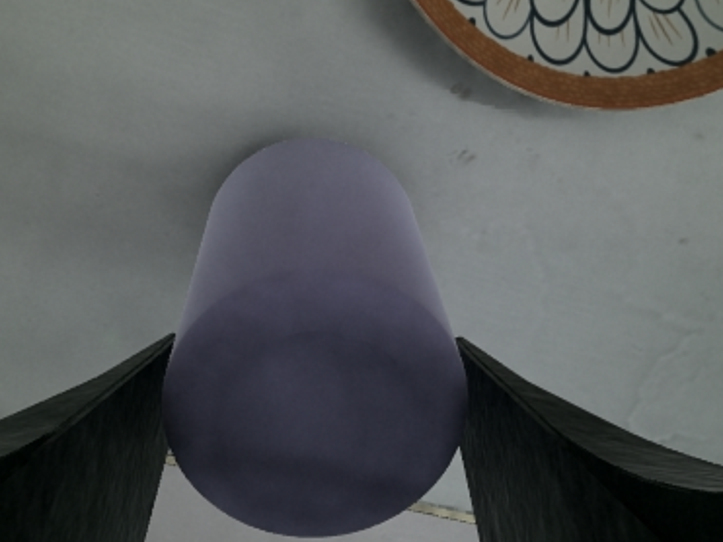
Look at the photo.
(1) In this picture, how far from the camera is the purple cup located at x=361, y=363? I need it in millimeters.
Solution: The depth is 105 millimetres.
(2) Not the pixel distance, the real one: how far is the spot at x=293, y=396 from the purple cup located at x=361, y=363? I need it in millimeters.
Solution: 15 millimetres or so.
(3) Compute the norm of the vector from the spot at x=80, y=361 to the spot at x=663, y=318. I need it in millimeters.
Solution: 282 millimetres
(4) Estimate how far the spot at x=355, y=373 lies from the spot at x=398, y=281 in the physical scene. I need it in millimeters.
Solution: ~20 millimetres
